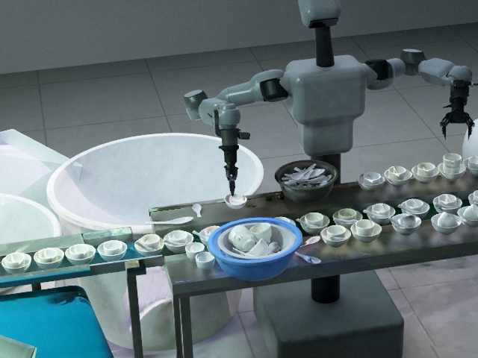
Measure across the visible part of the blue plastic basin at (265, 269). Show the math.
True span: about 32.1 cm
Opposite edges: (207, 249), (298, 249)
Span in the image = 298 - 207 = 91 px
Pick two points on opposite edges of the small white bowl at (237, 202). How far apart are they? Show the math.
True span: about 8.2 cm
Opposite edges: (224, 201), (246, 201)
Span in the image = 246 - 224 = 22 px
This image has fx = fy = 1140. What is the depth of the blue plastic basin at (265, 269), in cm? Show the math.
Distance = focal length * true span / span in the image = 1140 * 32.1 / 91 = 402.1 cm
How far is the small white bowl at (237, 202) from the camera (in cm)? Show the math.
Distance = focal length * true span / span in the image = 1140 * 8.2 / 22 = 424.9 cm
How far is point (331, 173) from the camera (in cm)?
460.0
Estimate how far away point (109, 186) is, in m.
5.542
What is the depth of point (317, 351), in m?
4.875
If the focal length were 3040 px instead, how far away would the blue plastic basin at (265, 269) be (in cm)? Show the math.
Distance = focal length * true span / span in the image = 3040 * 32.1 / 91 = 1072.4 cm
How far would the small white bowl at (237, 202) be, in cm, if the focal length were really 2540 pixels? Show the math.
Distance = focal length * true span / span in the image = 2540 * 8.2 / 22 = 946.7 cm
